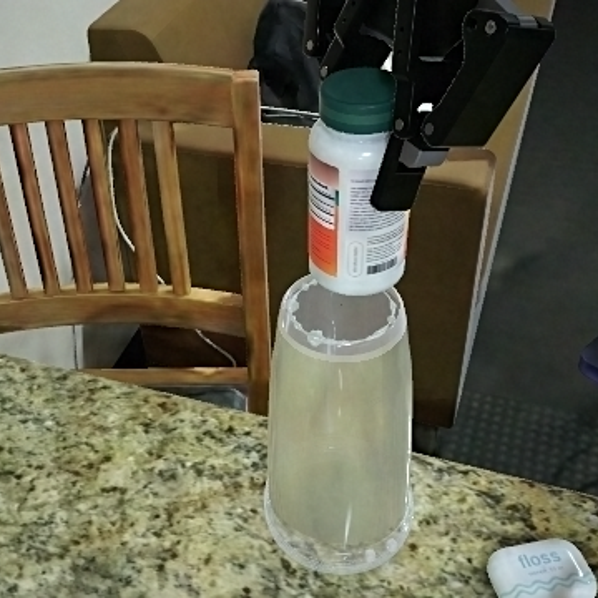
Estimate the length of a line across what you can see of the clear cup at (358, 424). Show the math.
Actual size ≈ 8.5 cm
Edge pixels: (267, 424), (411, 424)
Size in pixels = 411 - 267 = 144 px
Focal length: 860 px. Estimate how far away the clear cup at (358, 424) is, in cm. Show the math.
Distance from the camera = focal length × actual size / size in pixels = 860 × 8.5 / 144 = 50.8 cm
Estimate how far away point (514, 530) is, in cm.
57.5
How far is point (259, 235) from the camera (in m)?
1.063
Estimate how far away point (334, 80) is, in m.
0.399
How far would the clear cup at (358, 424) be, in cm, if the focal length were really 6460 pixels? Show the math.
Distance from the camera = focal length × actual size / size in pixels = 6460 × 8.5 / 144 = 381.3 cm
